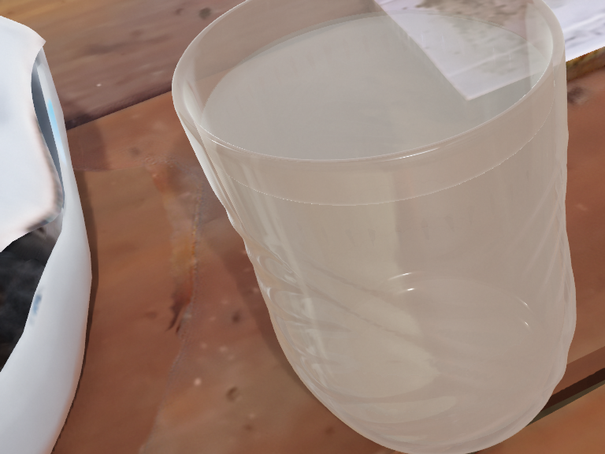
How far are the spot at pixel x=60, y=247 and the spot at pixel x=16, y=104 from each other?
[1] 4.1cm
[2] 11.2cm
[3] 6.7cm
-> [1]
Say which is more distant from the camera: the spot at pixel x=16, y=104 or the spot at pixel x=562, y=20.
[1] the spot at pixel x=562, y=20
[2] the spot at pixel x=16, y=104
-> [1]
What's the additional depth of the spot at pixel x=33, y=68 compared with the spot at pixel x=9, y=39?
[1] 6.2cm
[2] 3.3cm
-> [1]
